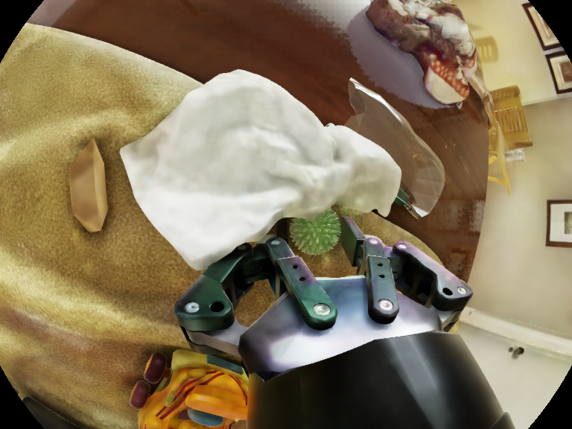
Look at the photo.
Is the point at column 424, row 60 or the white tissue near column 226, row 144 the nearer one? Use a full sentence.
Between the point at column 424, row 60 and the white tissue near column 226, row 144, the lens is nearest to the white tissue near column 226, row 144.
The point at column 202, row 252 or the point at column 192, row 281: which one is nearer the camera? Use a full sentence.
Looking at the point at column 202, row 252 and the point at column 192, row 281, what sits nearer the lens is the point at column 202, row 252.
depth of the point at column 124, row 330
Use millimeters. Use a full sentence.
The depth of the point at column 124, row 330 is 118 mm.
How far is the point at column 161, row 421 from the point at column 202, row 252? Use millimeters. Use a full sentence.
The 3D distance between the point at column 161, row 421 and the point at column 202, row 252 comes to 141 mm.
